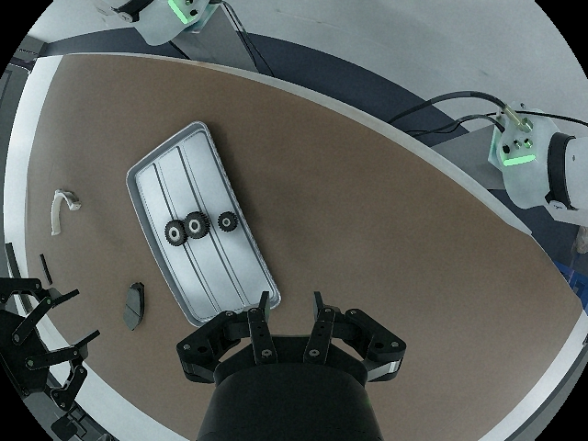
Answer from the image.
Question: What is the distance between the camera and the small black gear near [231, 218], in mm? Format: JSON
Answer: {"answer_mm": 237}

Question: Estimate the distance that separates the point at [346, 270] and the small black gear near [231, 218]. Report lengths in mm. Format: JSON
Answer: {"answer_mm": 140}

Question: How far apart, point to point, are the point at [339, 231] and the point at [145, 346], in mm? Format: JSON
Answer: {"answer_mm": 394}

